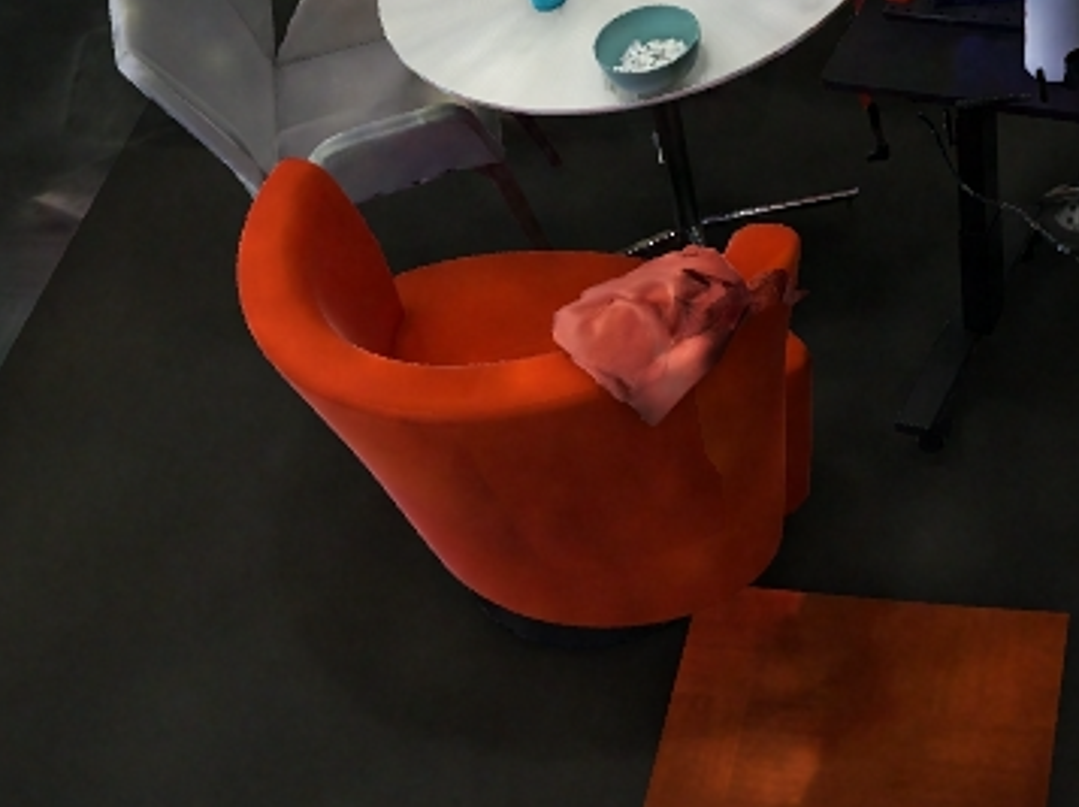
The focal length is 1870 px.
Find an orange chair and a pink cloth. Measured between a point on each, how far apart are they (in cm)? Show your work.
Orange chair: at (433, 400), depth ~ 265.5 cm
Pink cloth: at (624, 333), depth ~ 256.4 cm
Gap across the image ~ 27.7 cm
Depth gap = 265.5 - 256.4 = 9.1 cm
Distance = sqrt(gap across the image**2 + depth gap**2) = sqrt(27.7**2 + 9.1**2) = 29.2 cm
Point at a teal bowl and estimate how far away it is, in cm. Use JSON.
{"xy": [681, 19], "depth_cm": 301.0}
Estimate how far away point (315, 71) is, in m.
3.78
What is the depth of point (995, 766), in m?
2.95
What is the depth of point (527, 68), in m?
3.11
